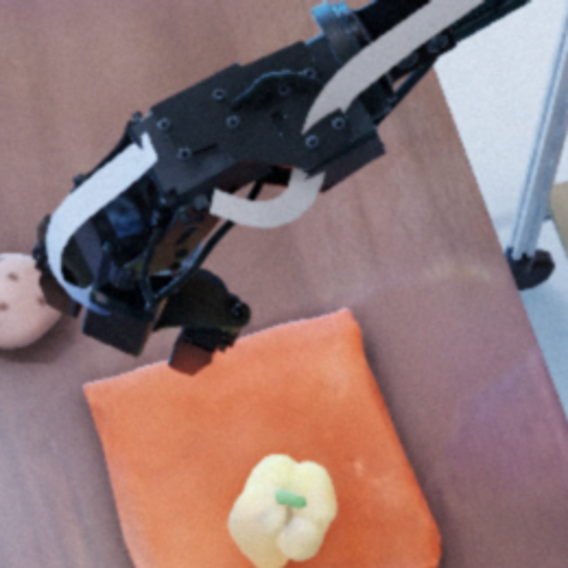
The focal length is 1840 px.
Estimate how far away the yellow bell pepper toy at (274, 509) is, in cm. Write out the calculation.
True span: about 4.3 cm
Endpoints: (242, 493), (323, 534)
Span in pixels = sqrt((323 - 242)^2 + (534 - 493)^2) = 91 px
Depth = focal length * true span / span in pixels = 1840 * 4.3 / 91 = 86.9 cm
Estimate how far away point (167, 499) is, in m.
0.940
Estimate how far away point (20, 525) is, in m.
0.946
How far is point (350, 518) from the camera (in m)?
0.930
